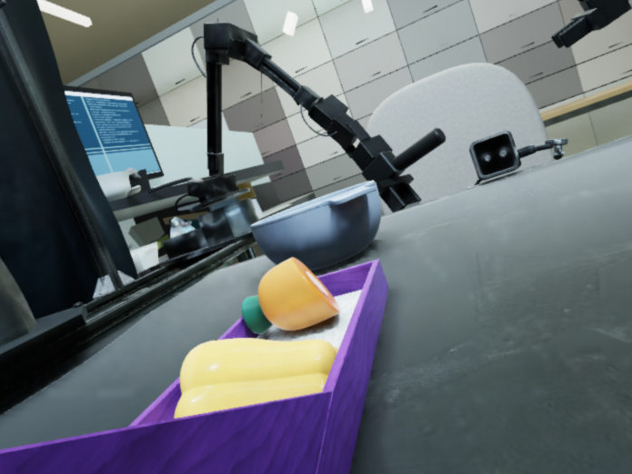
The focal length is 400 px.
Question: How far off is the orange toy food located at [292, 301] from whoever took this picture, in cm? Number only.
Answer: 18.5

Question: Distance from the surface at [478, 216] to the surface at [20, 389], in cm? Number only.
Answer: 39.0

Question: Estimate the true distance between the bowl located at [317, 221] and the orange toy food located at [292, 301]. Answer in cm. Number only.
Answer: 13.0

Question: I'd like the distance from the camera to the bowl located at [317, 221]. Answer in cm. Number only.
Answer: 30.8

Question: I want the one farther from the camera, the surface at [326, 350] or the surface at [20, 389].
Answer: surface at [20, 389]

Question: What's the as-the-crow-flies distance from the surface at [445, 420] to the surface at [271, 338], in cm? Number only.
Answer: 11.3

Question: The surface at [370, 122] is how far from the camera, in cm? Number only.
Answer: 111.8

